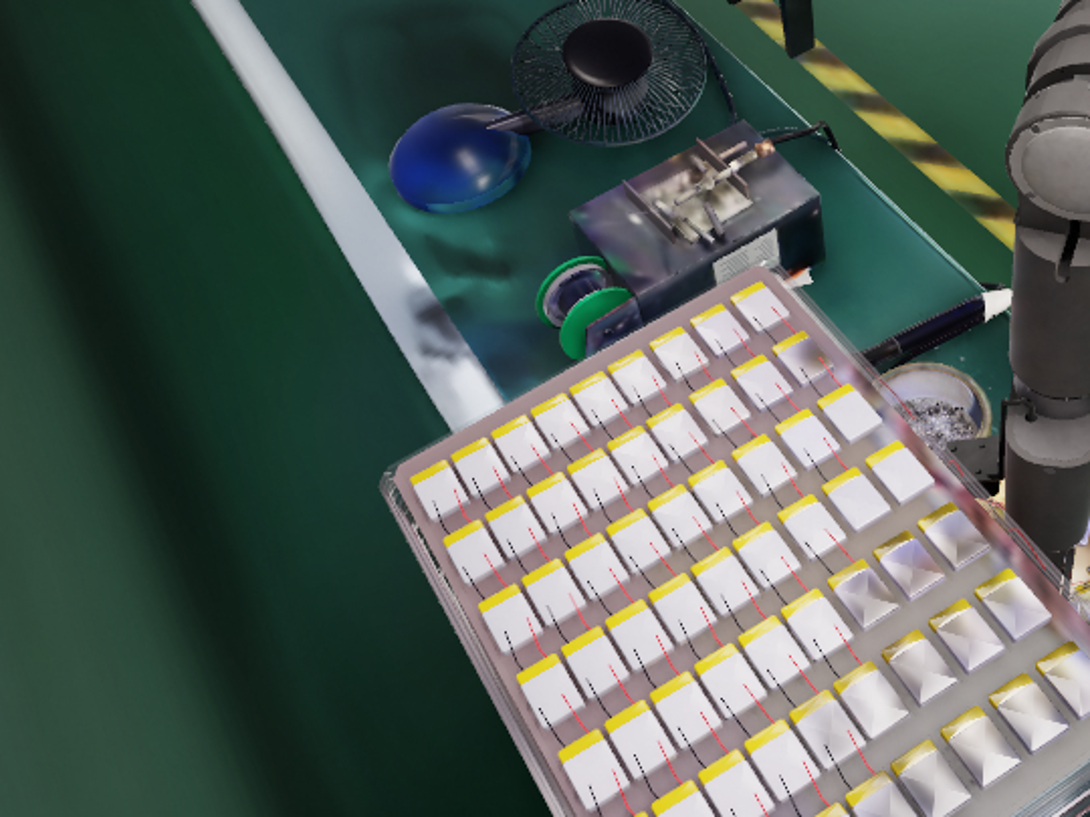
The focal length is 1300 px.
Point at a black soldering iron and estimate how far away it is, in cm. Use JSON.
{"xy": [977, 311], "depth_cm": 95.8}
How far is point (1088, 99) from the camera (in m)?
0.458
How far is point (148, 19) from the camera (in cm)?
134.4
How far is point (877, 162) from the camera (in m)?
2.136
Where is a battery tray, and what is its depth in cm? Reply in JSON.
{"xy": [1010, 789], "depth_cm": 50.5}
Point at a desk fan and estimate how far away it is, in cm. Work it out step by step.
Location: (481, 164)
Edge pixels: (389, 158), (696, 34)
Apparent size = √((696 − 389)² + (158 − 34)²) = 331 px
Physical size ≈ 28.6 cm
Depth = focal length × physical size / apparent size = 1300 × 28.6 / 331 = 112.3 cm
